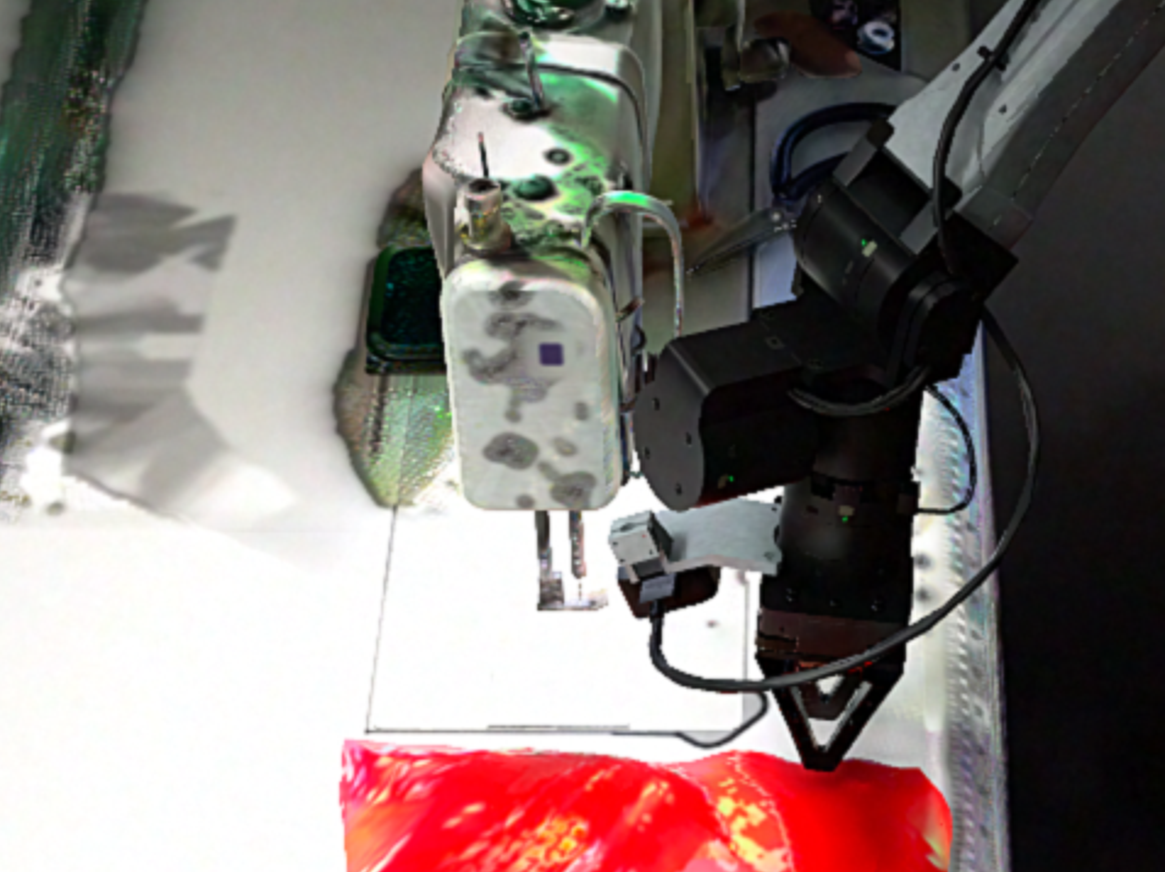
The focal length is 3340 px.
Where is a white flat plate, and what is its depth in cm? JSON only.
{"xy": [565, 697], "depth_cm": 160.0}
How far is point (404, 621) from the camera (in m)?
1.637
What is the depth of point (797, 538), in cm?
147.5
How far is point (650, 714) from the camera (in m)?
1.593
